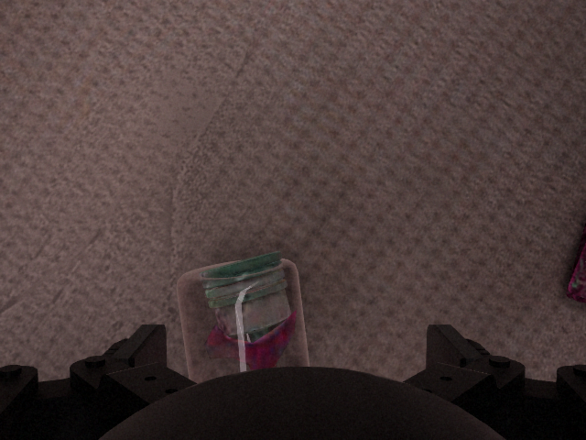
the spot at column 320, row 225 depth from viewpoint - 29.8cm.
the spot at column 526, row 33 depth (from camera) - 29.0cm.
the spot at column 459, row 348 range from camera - 15.9cm.
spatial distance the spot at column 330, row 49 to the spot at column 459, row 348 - 18.1cm.
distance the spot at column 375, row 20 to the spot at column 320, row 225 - 10.7cm.
